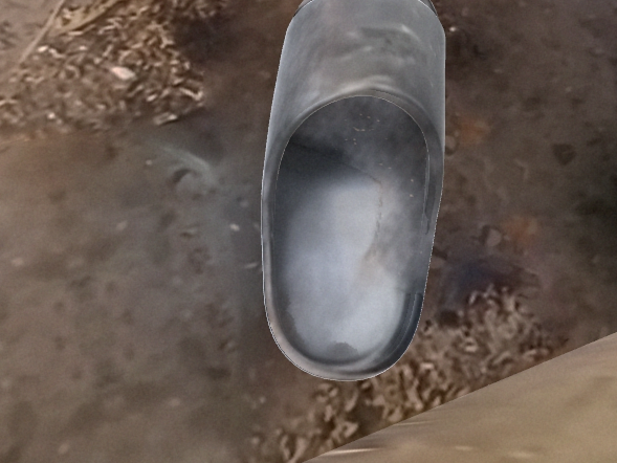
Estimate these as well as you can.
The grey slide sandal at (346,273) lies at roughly 23.3 cm from the camera.
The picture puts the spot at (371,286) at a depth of 23.2 cm.
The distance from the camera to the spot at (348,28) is 20.7 cm.
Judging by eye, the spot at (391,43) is 20.2 cm from the camera.
